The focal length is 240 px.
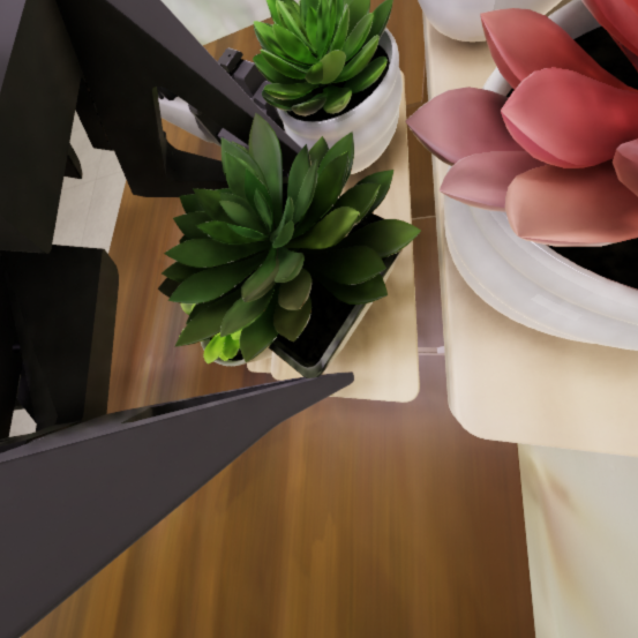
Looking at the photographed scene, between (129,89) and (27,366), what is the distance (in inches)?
3.24

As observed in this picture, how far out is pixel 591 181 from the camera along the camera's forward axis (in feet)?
0.089

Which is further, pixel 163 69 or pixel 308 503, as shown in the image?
pixel 308 503

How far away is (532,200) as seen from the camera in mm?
25

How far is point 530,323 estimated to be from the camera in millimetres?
52

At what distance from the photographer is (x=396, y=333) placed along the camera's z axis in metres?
0.120

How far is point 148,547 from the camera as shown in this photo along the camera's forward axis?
0.326m

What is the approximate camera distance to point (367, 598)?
0.786 ft

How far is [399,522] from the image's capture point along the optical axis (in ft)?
0.780

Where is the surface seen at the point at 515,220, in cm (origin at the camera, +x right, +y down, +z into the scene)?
(2.1, -1.1, 2.4)

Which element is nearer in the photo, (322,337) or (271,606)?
(322,337)

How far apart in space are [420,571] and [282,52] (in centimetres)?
37.2

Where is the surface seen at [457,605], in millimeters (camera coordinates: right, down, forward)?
(116, 234, 216)

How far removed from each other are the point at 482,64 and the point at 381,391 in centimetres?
13.6

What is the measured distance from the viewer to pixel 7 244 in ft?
0.148

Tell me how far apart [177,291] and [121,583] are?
0.466 meters

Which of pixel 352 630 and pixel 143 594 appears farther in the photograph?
pixel 143 594

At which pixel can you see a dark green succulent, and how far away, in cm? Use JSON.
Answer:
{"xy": [244, 248], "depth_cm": 7.3}
